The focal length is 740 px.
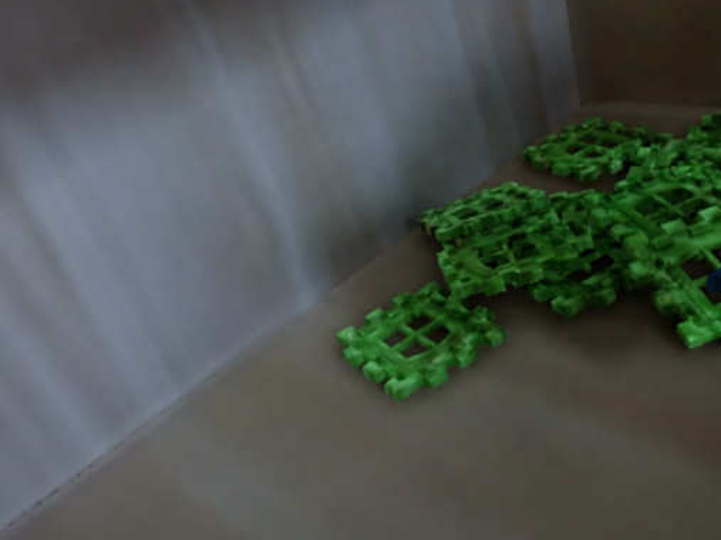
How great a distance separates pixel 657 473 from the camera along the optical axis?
21.4 cm

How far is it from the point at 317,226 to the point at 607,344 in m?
0.14

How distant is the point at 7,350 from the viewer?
257 millimetres

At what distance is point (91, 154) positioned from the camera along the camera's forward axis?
0.859 ft

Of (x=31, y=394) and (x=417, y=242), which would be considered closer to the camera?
(x=31, y=394)

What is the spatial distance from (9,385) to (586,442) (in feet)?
0.65

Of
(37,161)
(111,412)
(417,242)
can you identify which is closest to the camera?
(37,161)

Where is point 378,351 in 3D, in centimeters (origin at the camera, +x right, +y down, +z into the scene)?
(0.7, 3.2, 28.8)

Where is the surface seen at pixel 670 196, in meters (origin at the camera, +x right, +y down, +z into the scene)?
(0.127, -0.030, 0.313)

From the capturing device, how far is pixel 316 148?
32.8 centimetres

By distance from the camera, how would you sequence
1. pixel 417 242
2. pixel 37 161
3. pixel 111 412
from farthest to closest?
pixel 417 242 → pixel 111 412 → pixel 37 161

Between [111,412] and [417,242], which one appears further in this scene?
[417,242]

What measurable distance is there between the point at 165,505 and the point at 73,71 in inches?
6.08

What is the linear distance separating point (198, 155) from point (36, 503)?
0.489ft

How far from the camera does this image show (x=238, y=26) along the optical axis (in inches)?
11.40

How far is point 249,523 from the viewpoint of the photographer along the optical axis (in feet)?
0.77

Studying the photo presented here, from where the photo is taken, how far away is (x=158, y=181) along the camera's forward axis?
281 mm

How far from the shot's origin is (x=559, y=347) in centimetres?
26.8

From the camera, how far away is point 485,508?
0.22 meters

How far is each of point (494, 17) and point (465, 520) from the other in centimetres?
26.7

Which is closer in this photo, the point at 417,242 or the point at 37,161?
the point at 37,161

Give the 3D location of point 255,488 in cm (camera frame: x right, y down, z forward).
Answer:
(-3.6, 7.3, 24.8)

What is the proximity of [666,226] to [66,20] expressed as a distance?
22.6cm
